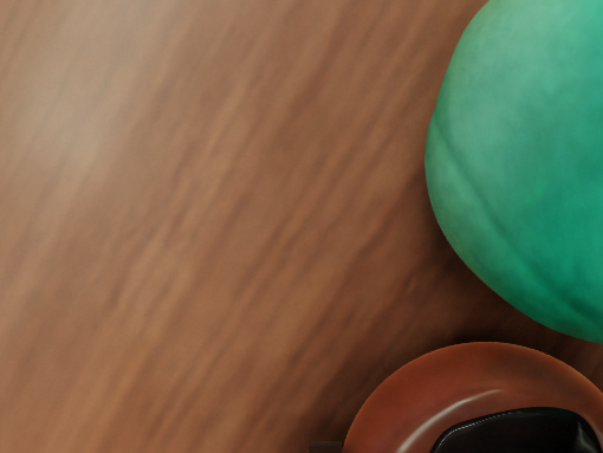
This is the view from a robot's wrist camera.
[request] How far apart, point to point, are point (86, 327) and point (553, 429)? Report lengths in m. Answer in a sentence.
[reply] The distance separating point (86, 327) and point (553, 429) is roughly 0.096 meters.
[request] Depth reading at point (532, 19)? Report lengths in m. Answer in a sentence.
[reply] The image puts point (532, 19) at a depth of 0.102 meters.
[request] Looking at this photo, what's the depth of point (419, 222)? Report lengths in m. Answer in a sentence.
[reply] Point (419, 222) is at a depth of 0.157 meters.
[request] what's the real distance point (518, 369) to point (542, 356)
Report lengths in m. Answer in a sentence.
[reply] Point (518, 369) and point (542, 356) sit about 0.010 meters from each other.
